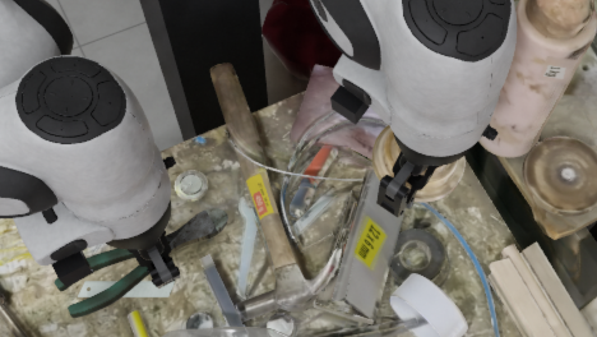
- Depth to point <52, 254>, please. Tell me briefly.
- Somewhere near 27.1 inches.
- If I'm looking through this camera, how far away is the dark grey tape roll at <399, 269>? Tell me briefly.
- Estimated at 36.1 inches.
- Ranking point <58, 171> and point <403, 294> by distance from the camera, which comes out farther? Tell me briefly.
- Probably point <403, 294>.
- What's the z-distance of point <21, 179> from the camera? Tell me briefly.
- About 23.6 inches.
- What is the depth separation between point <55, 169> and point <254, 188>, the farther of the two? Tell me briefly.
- 14.1 inches, approximately.
